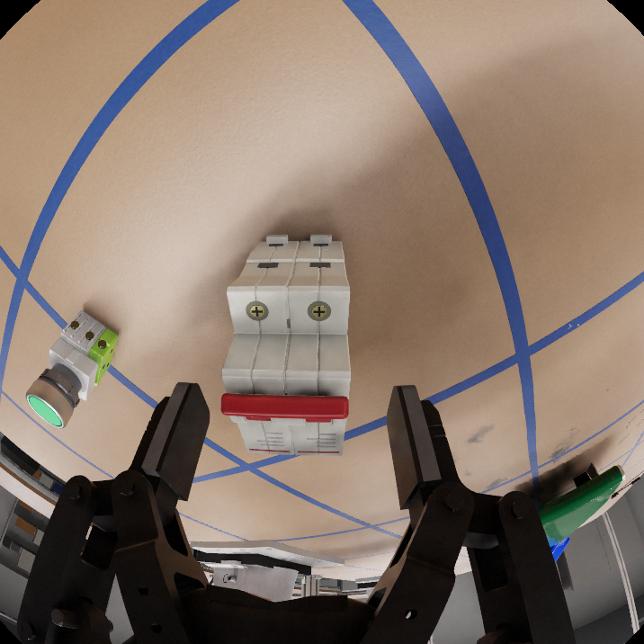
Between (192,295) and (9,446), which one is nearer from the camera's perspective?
(192,295)

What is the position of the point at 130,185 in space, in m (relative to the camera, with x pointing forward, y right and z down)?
(0.106, -0.086, -0.062)

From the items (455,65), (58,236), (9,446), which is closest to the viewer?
(455,65)

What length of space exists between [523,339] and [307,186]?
150 millimetres

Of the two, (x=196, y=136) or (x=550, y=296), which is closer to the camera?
(x=196, y=136)

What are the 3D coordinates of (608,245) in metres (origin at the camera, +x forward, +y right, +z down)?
(0.114, 0.168, -0.047)

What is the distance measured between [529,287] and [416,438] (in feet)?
0.377

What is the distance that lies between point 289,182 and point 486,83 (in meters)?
0.093

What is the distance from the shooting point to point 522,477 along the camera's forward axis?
28.6 cm

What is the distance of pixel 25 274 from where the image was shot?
127 millimetres

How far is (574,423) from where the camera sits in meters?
0.219

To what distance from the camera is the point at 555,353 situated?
0.162m

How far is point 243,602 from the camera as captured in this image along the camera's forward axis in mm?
42

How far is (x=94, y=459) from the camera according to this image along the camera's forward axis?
0.272 metres

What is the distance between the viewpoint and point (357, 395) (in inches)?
7.13

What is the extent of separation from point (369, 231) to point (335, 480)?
230mm

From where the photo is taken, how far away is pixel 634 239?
0.358 ft
